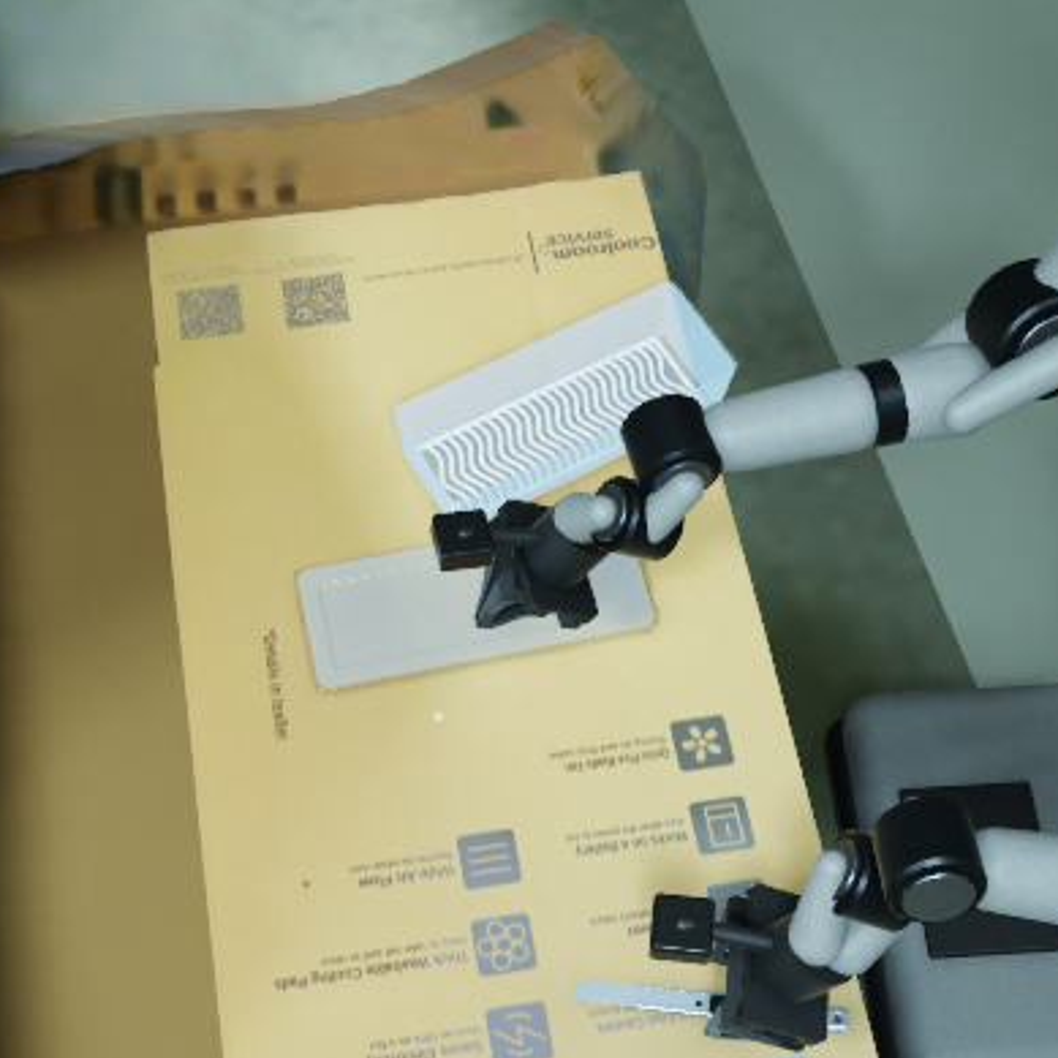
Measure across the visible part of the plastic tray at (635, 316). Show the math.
Physical span ≈ 12.4 cm
Edge pixels: (538, 336), (599, 467)
Span in pixels = sqrt((599 - 538)^2 + (467 - 336)^2) = 145 px
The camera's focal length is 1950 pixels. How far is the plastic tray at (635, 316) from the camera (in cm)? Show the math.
Distance = focal length * physical span / span in pixels = 1950 * 12.4 / 145 = 166.8 cm
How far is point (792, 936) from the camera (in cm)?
130.4
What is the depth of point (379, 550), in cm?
164.6
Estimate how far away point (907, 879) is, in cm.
121.2
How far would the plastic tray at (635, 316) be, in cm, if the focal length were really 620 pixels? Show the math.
Distance = focal length * physical span / span in pixels = 620 * 12.4 / 145 = 53.0 cm
